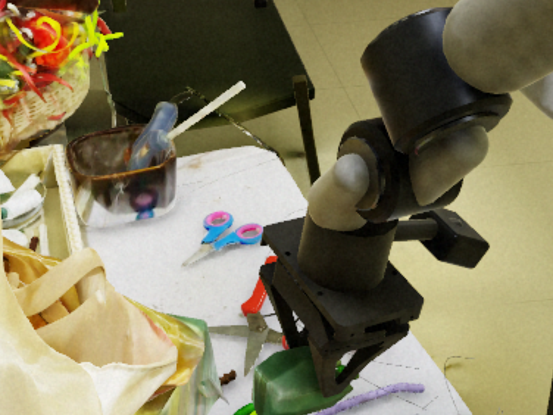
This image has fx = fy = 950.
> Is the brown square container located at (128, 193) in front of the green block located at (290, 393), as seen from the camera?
no
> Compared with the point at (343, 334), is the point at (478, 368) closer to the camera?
no
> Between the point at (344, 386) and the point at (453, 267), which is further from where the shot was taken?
the point at (453, 267)
